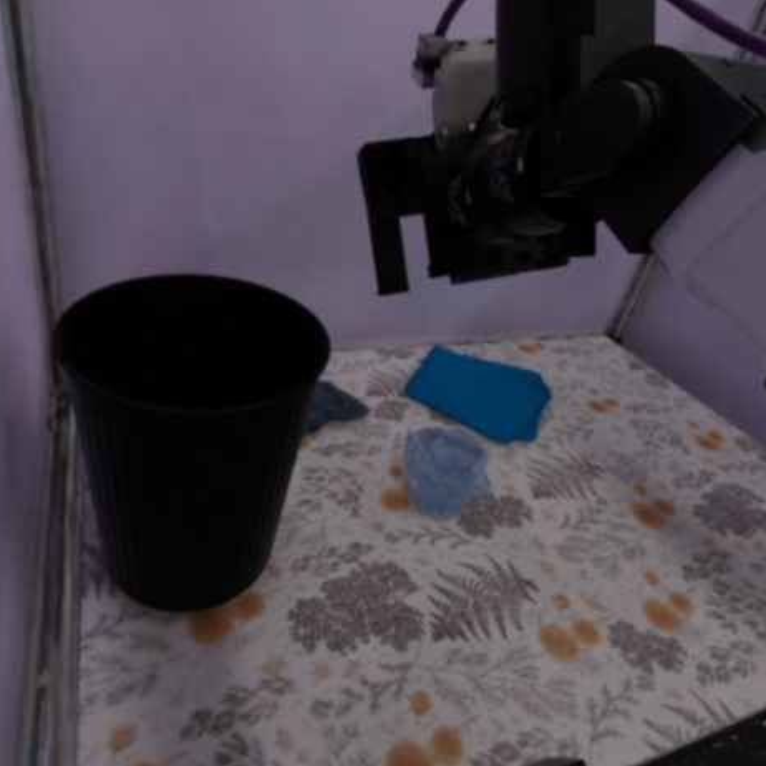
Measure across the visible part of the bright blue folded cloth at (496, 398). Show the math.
True size ≈ 22.1 cm
Edges: (417, 369), (540, 415)
Apparent size = √((540 − 417)² + (415 − 369)²) = 131 px
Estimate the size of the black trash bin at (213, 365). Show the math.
True size ≈ 33.4 cm
Edges: (174, 273), (250, 586)
Apparent size = √((250 − 174)² + (586 − 273)²) = 322 px
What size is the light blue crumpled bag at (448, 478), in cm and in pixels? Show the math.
True size ≈ 11.5 cm
Edges: (442, 429), (453, 518)
Apparent size = √((453 − 442)² + (518 − 429)²) = 90 px
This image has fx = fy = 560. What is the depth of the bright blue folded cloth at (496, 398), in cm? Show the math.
Distance = focal length × true size ÷ apparent size = 560 × 22.1 ÷ 131 = 94.5 cm
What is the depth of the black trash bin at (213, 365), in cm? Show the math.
Distance = focal length × true size ÷ apparent size = 560 × 33.4 ÷ 322 = 58.1 cm
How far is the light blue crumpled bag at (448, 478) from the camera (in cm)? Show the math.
Distance = focal length × true size ÷ apparent size = 560 × 11.5 ÷ 90 = 71.6 cm
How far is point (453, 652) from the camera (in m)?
0.563
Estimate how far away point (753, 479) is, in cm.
89.1
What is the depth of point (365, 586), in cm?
61.4
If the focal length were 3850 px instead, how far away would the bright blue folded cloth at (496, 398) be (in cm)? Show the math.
Distance = focal length × true size ÷ apparent size = 3850 × 22.1 ÷ 131 = 649.5 cm
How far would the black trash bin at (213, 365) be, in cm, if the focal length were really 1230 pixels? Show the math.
Distance = focal length × true size ÷ apparent size = 1230 × 33.4 ÷ 322 = 127.6 cm
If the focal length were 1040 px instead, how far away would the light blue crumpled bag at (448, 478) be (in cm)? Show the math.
Distance = focal length × true size ÷ apparent size = 1040 × 11.5 ÷ 90 = 132.9 cm
